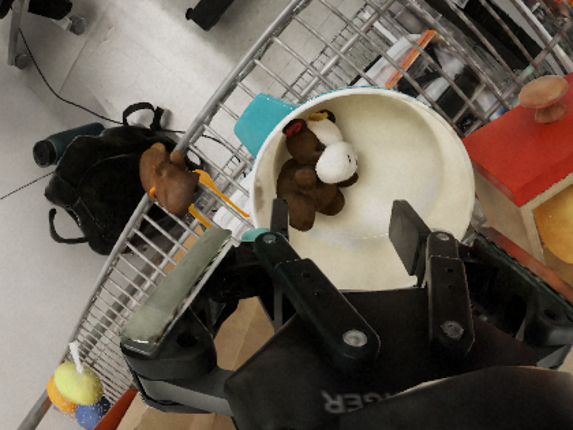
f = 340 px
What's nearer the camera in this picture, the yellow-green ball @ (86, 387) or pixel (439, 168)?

pixel (439, 168)

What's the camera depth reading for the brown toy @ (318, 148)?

18.8 cm

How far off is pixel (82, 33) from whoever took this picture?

88.2 cm

